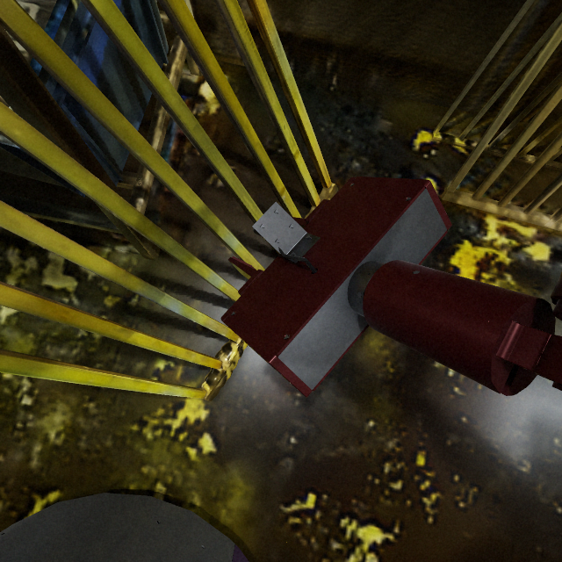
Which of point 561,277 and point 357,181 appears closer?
point 561,277

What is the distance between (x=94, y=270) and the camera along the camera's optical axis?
1.308 feet

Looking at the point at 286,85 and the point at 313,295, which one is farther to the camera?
the point at 286,85

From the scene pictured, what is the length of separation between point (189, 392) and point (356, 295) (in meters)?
0.470

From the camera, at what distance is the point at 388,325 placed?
0.746 ft

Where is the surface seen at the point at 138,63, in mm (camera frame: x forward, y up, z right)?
(348, 185, -121)

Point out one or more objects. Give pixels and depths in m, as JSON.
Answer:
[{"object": "yellow slatted rack", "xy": [28, 300], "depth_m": 0.353}, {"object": "brown slatted rack", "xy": [535, 68], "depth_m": 0.551}]

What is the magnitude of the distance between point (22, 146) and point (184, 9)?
18.9cm

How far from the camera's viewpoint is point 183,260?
0.506 meters

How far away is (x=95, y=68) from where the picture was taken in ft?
1.636

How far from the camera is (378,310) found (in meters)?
0.232

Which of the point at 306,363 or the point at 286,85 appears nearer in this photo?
the point at 306,363

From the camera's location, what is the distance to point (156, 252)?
0.763m

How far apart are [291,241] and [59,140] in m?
0.265

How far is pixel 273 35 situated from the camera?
0.479 meters

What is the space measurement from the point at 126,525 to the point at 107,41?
610mm

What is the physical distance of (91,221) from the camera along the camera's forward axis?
2.110 feet

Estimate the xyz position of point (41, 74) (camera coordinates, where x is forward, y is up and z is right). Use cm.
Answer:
(39.4, 19.9, -23.0)
